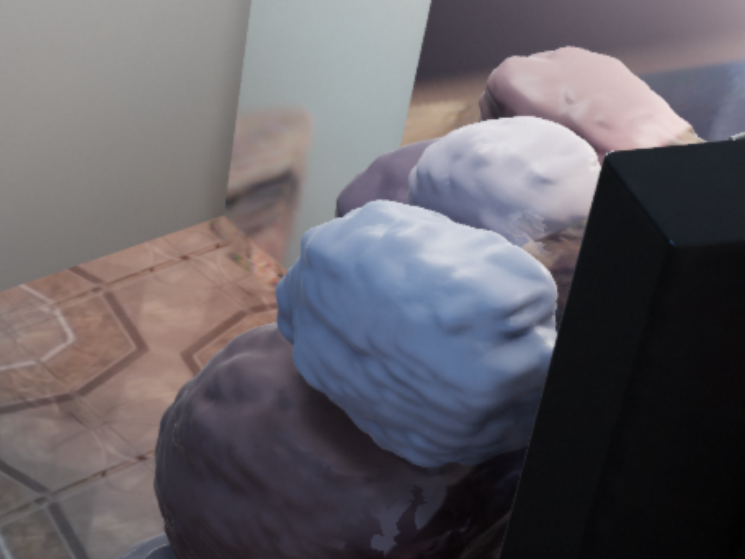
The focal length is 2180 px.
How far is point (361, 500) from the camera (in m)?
2.584
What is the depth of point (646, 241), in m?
1.891
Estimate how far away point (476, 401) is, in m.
2.423
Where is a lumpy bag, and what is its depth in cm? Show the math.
Position in the image: (469, 373)
Edge pixels: (375, 442), (451, 220)
Apparent span = sqrt((451 - 375)^2 + (442 - 220)^2) = 235 px
Actual span ≈ 27.8 cm
Distance from the camera = focal length * actual span / apparent span = 2180 * 27.8 / 235 = 257.9 cm
